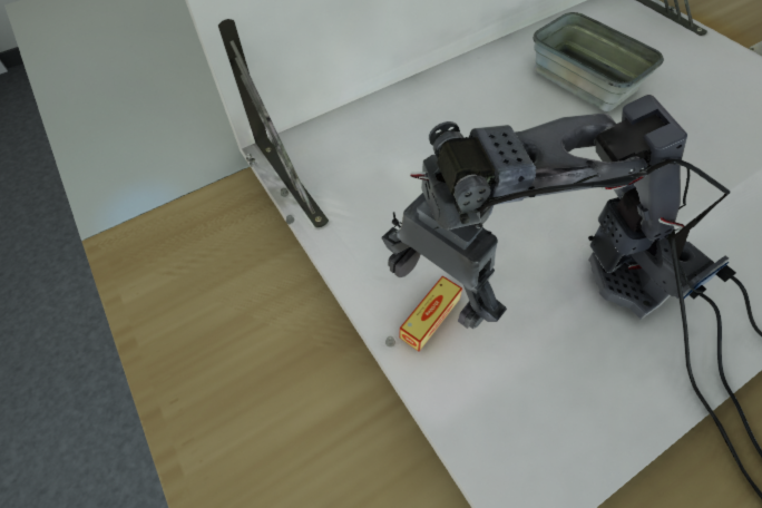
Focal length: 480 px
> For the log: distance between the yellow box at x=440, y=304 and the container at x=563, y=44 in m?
0.537m.
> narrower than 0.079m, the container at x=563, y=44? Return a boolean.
False
